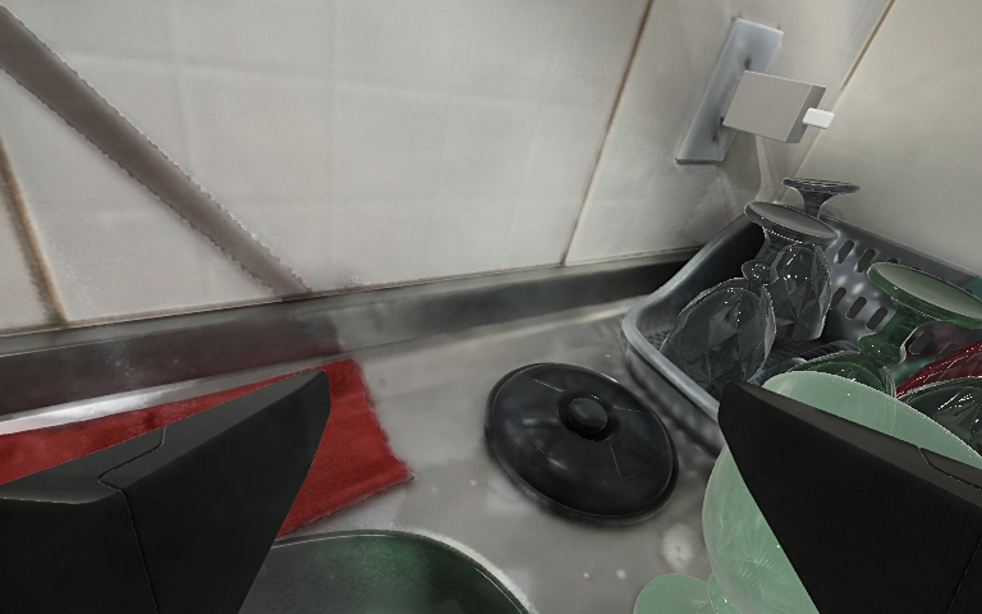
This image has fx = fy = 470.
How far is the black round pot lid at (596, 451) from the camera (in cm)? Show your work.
Physical size ≈ 14.3 cm
Edges: (487, 396), (674, 490)
Size in pixels = √((674 − 487)² + (490 − 396)²) = 209 px
Depth = focal length × physical size ÷ size in pixels = 470 × 14.3 ÷ 209 = 32.2 cm
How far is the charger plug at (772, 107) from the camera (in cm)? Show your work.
Physical size ≈ 8.4 cm
Edges: (726, 98), (832, 120)
Size in pixels = √((832 − 726)² + (120 − 98)²) = 108 px
Depth = focal length × physical size ÷ size in pixels = 470 × 8.4 ÷ 108 = 36.6 cm
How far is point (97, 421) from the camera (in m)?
0.257
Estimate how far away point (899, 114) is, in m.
0.466
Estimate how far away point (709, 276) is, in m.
0.481
